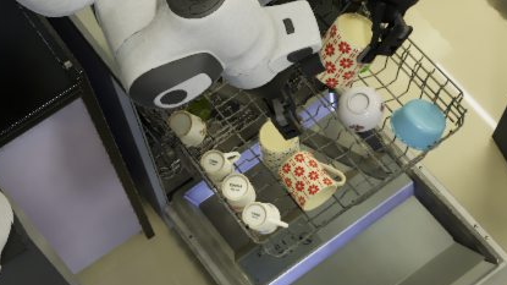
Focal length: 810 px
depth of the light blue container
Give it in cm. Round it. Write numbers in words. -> one hundred sixty centimetres
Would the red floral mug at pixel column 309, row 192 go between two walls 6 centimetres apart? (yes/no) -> no
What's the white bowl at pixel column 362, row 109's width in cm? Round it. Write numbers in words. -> nine centimetres
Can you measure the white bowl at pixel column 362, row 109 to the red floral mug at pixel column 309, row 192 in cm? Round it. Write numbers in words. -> twenty-two centimetres
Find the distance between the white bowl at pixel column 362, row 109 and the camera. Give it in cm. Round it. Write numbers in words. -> one hundred sixty-four centimetres
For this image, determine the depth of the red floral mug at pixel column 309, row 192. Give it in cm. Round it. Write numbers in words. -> one hundred fifty-seven centimetres
